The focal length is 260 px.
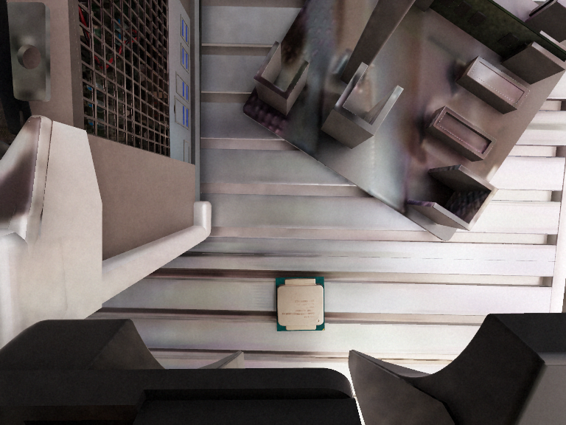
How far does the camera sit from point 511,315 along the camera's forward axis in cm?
4.7

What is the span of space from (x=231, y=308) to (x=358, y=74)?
22.0 cm

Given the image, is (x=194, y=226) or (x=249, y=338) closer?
(x=194, y=226)

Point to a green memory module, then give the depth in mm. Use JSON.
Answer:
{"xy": [481, 18], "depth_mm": 199}

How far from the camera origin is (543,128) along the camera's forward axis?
0.229 metres

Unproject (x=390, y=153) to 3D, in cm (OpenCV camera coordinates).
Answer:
(9.6, -5.2, 22.7)

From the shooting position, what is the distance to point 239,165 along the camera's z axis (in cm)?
23.2

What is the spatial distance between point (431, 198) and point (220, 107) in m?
0.205

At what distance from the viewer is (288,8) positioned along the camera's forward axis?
221mm

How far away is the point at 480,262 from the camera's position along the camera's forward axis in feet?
0.785

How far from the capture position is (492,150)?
226 mm

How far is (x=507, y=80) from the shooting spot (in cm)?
20.9

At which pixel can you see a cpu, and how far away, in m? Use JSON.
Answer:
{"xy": [299, 294], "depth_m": 0.237}

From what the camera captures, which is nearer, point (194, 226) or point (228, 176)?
point (194, 226)

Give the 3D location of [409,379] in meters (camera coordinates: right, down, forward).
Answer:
(0.039, 0.051, 0.078)

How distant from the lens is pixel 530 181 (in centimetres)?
23.3

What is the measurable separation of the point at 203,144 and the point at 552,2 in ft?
0.977

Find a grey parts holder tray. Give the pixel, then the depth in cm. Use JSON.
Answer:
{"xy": [398, 80], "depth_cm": 22.1}

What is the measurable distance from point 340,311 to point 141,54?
0.278 meters

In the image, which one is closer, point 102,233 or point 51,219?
point 51,219
